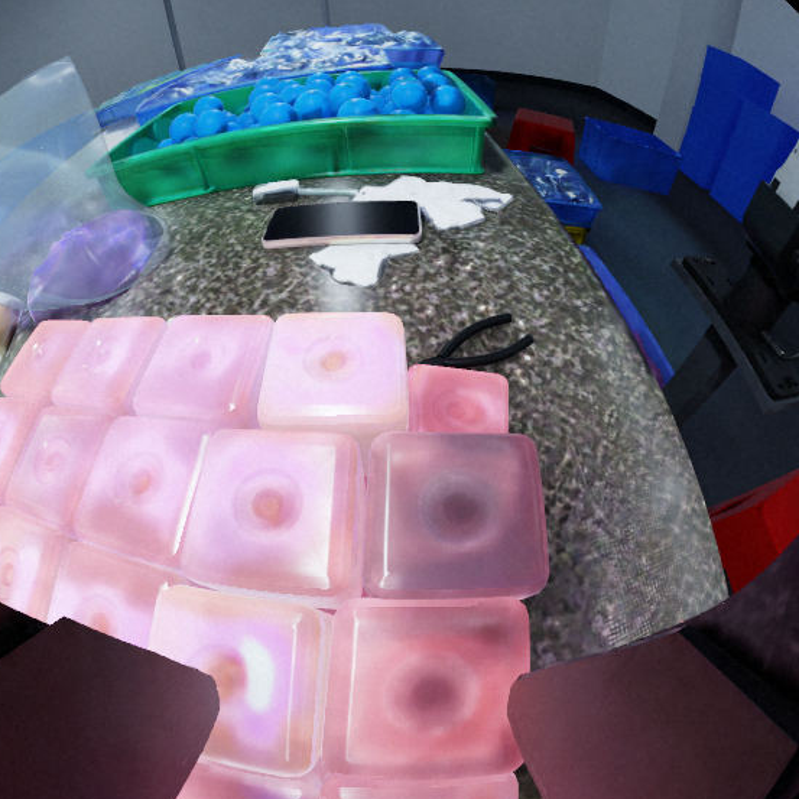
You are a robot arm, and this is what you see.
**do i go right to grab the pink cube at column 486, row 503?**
yes

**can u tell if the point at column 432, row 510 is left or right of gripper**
right

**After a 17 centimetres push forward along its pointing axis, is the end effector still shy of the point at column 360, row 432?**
no

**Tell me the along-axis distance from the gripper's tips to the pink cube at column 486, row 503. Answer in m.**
0.048

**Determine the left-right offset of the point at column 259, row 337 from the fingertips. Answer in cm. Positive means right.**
-4.4

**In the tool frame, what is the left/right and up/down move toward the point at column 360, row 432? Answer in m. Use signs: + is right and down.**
[-0.001, -0.049]

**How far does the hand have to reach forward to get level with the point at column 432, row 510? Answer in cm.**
4.8

